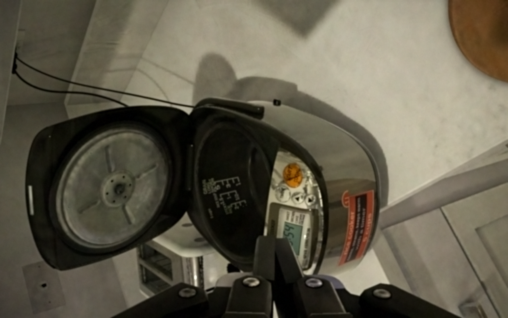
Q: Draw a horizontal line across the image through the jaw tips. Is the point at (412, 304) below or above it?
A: below
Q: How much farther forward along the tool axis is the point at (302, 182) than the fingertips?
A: 36.5 centimetres
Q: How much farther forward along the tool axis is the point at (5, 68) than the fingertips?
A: 5.0 centimetres
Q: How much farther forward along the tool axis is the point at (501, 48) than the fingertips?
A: 34.4 centimetres
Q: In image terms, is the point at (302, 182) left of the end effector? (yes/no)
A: no
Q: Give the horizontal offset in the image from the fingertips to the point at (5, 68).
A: 12.3 centimetres to the left
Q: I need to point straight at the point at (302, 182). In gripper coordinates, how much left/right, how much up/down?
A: 4.9 centimetres to the right / 7.1 centimetres down
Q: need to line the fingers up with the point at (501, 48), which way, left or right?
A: right
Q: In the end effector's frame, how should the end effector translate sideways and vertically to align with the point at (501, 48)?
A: 25.7 centimetres to the right / 8.4 centimetres up
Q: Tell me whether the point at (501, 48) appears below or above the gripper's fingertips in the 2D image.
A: above
